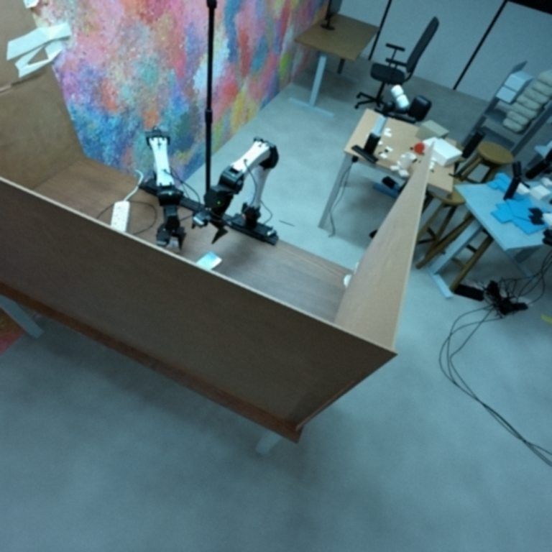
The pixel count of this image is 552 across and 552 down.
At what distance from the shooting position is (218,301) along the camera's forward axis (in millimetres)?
605

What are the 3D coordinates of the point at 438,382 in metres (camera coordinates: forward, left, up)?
(2.138, -1.123, -0.736)

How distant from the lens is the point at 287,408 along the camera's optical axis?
3.198ft

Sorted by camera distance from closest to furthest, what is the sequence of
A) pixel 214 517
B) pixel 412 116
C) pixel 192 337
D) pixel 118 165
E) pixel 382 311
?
1. pixel 382 311
2. pixel 192 337
3. pixel 214 517
4. pixel 412 116
5. pixel 118 165

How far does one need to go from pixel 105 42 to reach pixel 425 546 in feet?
10.033

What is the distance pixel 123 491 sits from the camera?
4.979 ft

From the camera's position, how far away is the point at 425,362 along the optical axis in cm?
221.4

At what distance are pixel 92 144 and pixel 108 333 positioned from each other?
4.032 ft

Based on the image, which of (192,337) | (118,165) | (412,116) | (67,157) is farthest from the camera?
(118,165)

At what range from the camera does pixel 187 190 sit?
2845 millimetres

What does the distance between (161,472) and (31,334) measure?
3.678ft

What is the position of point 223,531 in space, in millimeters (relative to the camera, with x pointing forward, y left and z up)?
(1493, 251, -1230)

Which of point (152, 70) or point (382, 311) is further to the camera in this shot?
point (152, 70)

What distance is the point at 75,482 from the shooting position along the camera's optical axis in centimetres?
150.8

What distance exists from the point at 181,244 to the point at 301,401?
855mm

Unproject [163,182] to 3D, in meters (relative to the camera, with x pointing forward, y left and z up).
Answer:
(1.219, 0.442, 0.369)

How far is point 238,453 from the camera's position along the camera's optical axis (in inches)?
66.62

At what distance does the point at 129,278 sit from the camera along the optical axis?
68.6 centimetres

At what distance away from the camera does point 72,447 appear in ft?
5.208

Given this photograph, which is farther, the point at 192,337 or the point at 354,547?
the point at 354,547

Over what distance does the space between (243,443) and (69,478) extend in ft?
2.806

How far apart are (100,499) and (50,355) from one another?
2.776 feet

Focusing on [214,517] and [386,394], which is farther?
[386,394]
